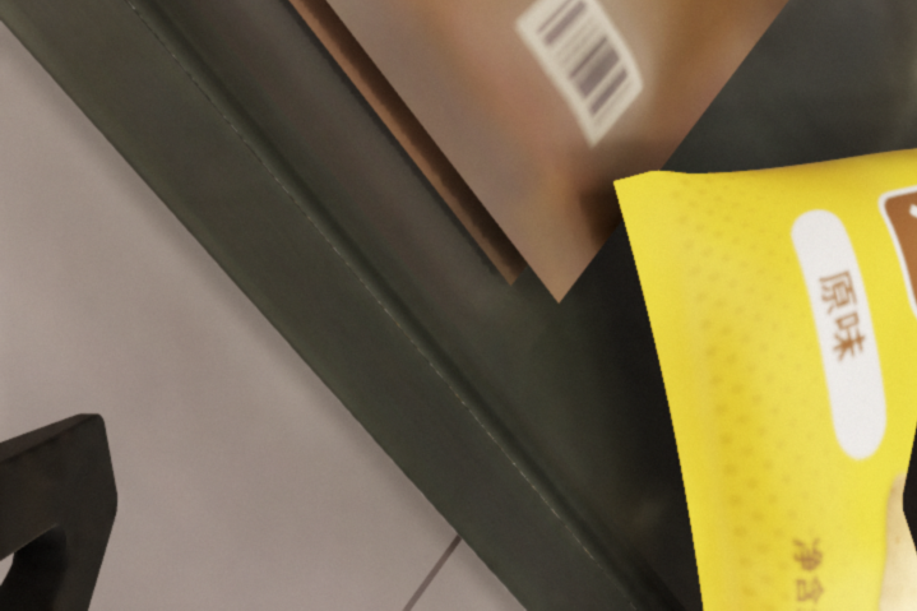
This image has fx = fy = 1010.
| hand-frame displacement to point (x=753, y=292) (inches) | 2.5 to the right / 1.5 down / 4.9 forward |
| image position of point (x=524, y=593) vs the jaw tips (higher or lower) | lower |
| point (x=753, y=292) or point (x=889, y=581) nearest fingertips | point (x=753, y=292) |
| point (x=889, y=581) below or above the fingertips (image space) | below |
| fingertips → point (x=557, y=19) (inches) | 6.2 |
